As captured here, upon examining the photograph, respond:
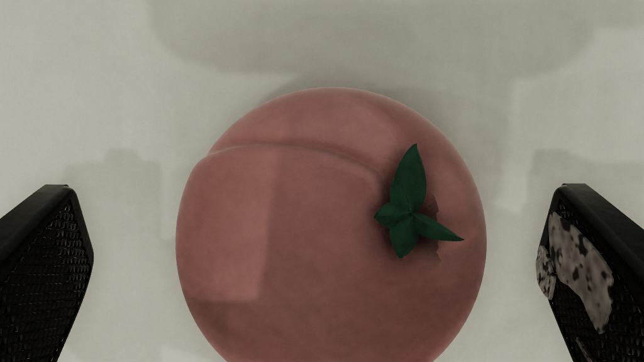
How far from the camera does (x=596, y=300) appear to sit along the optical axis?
10.5 cm

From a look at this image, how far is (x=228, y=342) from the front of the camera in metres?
0.106

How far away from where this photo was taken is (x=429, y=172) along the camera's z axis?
0.104 m

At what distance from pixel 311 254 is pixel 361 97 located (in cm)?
3.3

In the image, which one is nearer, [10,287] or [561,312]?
[10,287]

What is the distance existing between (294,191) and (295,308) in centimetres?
1.9

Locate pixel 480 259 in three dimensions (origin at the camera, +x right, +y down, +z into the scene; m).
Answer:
(0.029, 0.015, 0.111)

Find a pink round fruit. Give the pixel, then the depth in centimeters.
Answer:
[374,190], 9.9 centimeters

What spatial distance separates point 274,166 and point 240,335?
0.098ft

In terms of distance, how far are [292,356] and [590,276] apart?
0.054m

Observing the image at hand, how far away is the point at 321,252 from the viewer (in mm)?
96

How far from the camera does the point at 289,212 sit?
9.7 cm

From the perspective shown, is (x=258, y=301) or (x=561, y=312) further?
(x=561, y=312)

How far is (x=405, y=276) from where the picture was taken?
9.9 cm

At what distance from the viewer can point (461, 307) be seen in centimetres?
10.8

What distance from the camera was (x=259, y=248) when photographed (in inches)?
3.84

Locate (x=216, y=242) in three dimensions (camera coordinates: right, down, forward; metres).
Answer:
(-0.018, 0.010, 0.102)
